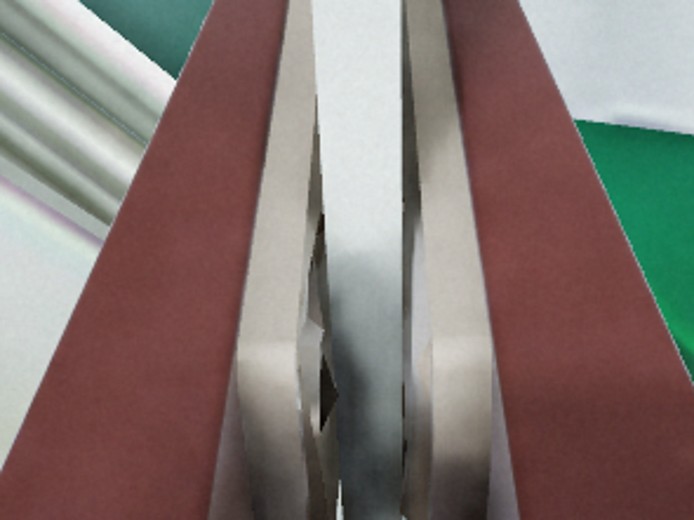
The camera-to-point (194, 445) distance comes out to 3 centimetres.
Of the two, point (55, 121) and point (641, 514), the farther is point (55, 121).
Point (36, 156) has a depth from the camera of 16 centimetres.
